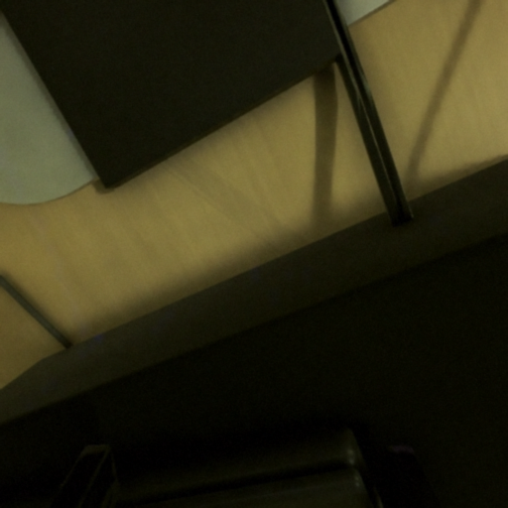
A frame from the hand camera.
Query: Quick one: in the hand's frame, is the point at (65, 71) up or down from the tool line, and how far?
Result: Up: 0.140 meters
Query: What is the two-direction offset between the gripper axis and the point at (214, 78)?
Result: Left: 0.018 meters, then up: 0.134 meters
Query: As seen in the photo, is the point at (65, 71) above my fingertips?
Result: Yes
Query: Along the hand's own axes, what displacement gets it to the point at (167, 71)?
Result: Left: 0.042 meters, then up: 0.138 meters, then forward: 0.084 meters
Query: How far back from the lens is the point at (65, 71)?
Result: 0.152 meters
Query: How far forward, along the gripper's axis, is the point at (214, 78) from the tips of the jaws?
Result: 0.081 meters
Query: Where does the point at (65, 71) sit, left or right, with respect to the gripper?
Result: Left
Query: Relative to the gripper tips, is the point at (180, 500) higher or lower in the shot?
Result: Lower
